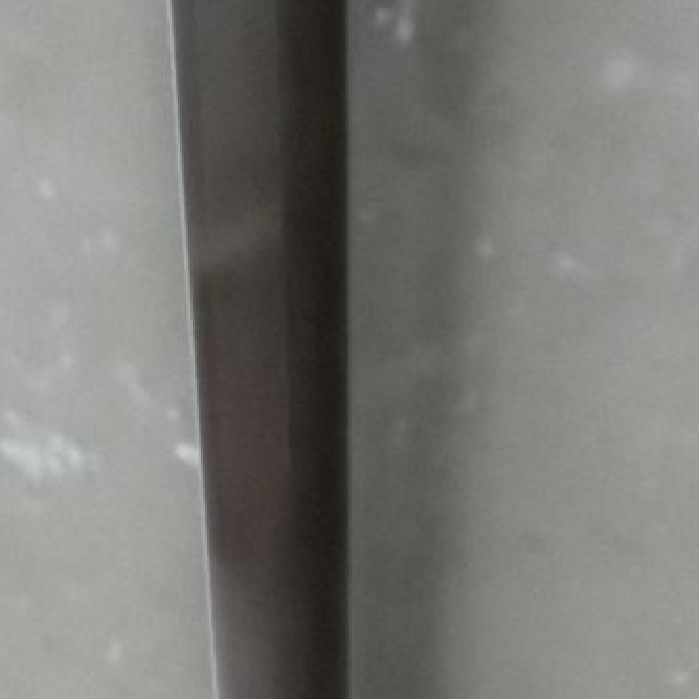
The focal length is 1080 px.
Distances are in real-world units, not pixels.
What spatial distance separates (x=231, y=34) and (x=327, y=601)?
71 millimetres

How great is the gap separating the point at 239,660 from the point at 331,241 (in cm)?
5.7

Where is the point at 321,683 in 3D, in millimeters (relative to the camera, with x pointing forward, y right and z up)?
(142, -4, -43)

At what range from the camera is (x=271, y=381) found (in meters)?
0.120

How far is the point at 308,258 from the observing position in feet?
0.377

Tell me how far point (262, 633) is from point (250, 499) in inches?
0.77

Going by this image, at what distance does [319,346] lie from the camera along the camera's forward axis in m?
0.120

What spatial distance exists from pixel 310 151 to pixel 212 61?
13 mm

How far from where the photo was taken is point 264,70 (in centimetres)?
10.4

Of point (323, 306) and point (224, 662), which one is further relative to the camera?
point (224, 662)

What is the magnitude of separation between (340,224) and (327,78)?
0.017m

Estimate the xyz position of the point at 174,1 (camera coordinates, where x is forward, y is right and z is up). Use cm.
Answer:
(10.6, -1.7, 3.5)

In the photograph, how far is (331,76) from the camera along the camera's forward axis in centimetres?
10.8

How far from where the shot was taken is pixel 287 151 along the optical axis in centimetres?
10.8

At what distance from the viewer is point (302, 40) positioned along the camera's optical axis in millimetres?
104

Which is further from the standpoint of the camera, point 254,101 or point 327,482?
point 327,482

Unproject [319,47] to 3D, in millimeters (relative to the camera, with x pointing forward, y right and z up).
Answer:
(106, -3, 30)

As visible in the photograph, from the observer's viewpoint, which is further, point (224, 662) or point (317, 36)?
point (224, 662)

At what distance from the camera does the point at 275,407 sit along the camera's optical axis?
0.398 ft

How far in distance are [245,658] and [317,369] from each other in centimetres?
4.2

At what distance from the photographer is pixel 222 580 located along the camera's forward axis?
0.444 feet
